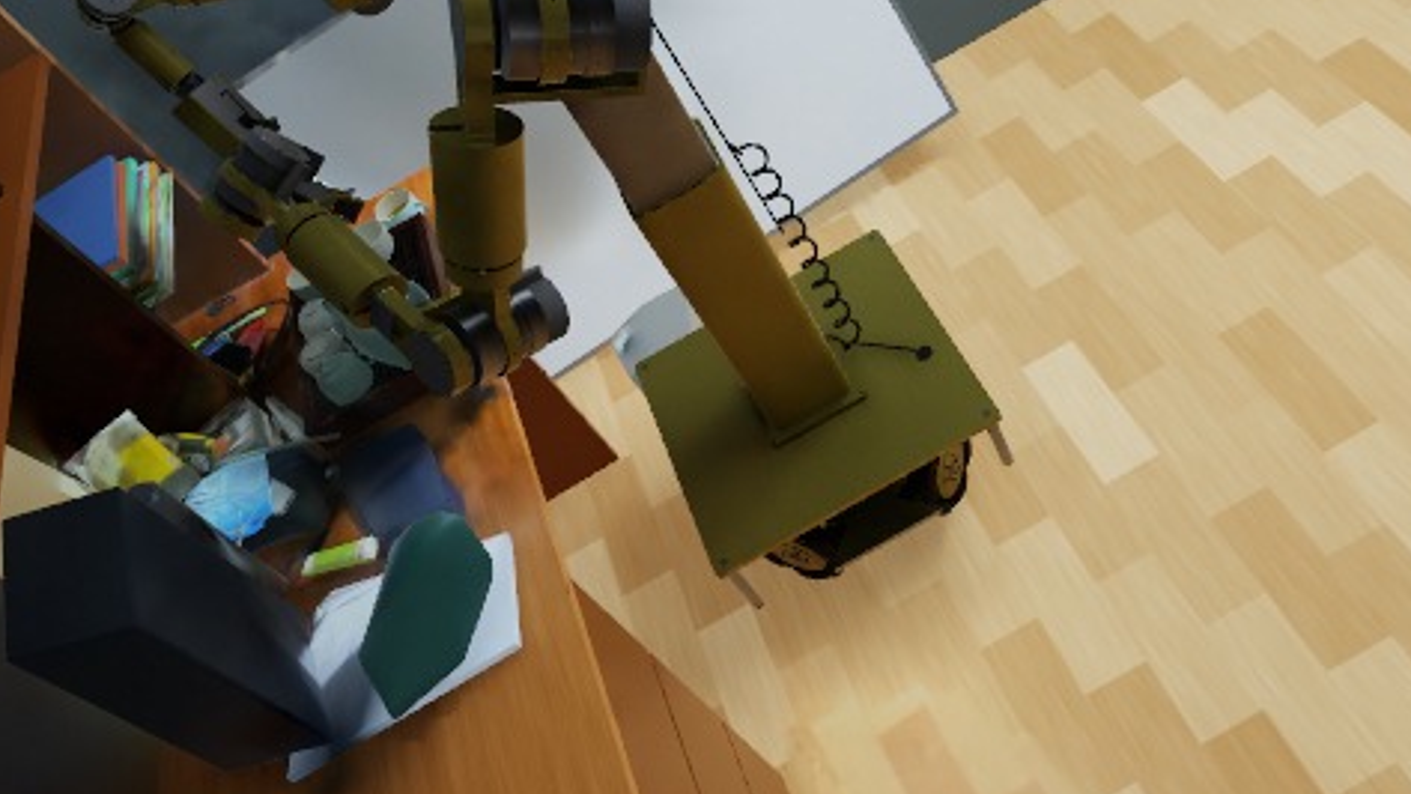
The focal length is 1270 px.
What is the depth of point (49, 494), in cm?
148.3
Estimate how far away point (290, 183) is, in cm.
129.5
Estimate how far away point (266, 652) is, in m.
1.352
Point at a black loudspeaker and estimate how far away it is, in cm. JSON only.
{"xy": [135, 580], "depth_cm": 120.2}
